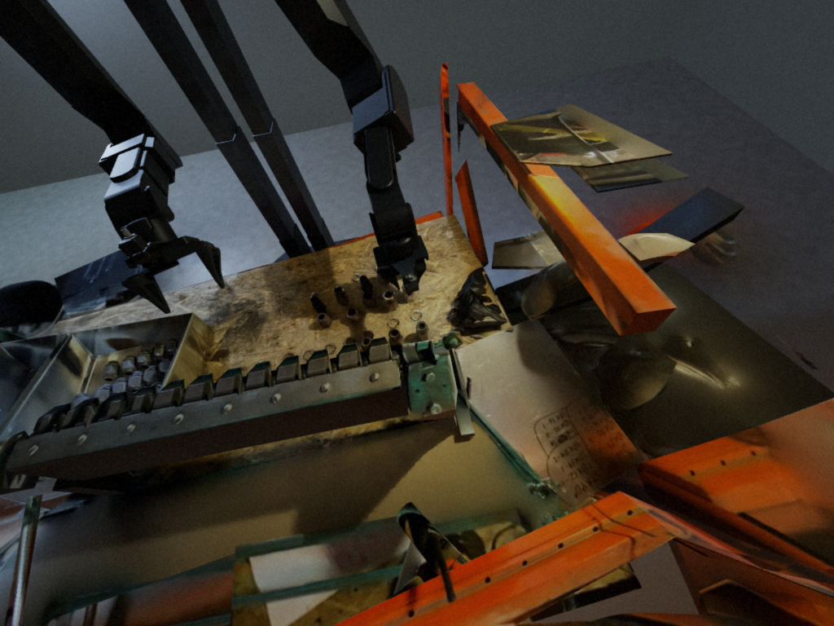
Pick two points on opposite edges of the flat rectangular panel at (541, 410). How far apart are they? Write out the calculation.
True size ≈ 20.0 cm
Opposite edges: (499, 443), (583, 379)
Apparent size = √((583 − 499)² + (443 − 379)²) = 106 px
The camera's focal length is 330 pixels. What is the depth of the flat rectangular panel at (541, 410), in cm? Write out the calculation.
Depth = focal length × true size / apparent size = 330 × 20.0 / 106 = 62.3 cm
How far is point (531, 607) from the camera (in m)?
0.318
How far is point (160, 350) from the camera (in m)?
0.757
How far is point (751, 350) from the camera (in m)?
0.662
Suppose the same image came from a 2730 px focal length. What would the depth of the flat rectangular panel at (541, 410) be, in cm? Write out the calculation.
Depth = focal length × true size / apparent size = 2730 × 20.0 / 106 = 515.1 cm
